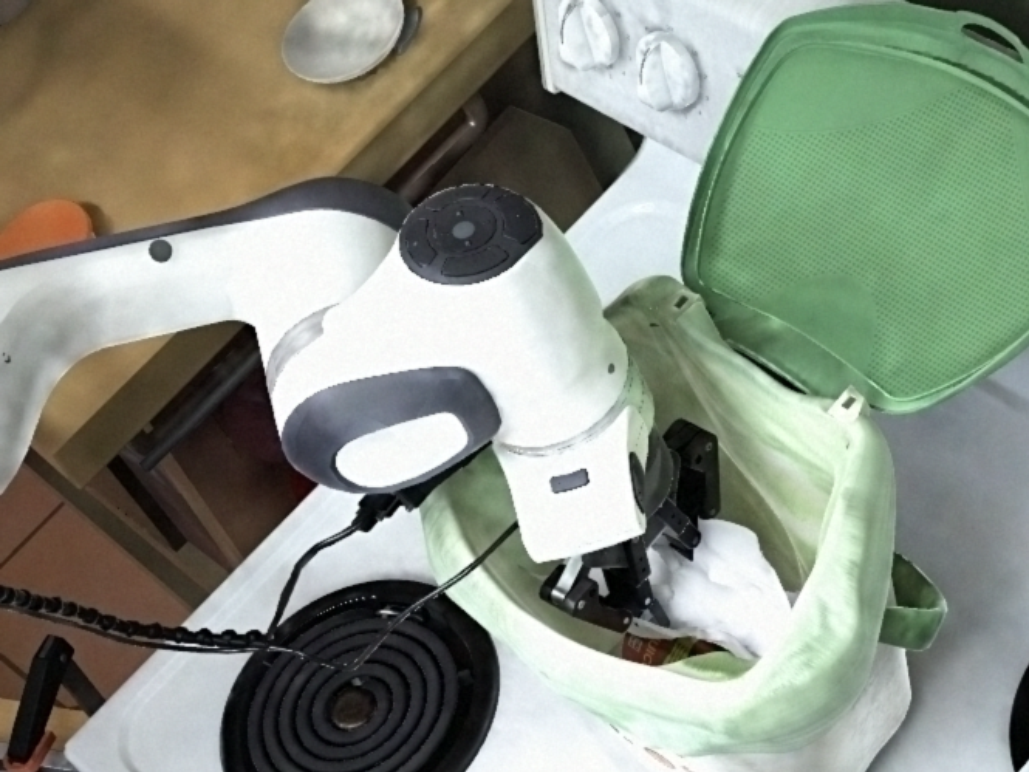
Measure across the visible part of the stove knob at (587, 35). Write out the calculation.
Physical size ≈ 3.7 cm
Edges: (560, 35), (617, 35)
Size in the image = 617 - 560 = 57 px
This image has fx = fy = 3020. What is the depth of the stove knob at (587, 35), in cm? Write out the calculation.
Distance = focal length * physical size / size in the image = 3020 * 3.7 / 57 = 196.0 cm
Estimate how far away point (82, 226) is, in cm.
224.1
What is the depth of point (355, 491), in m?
1.56
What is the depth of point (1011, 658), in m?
1.78
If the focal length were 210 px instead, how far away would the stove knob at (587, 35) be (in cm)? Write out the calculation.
Distance = focal length * physical size / size in the image = 210 * 3.7 / 57 = 13.6 cm
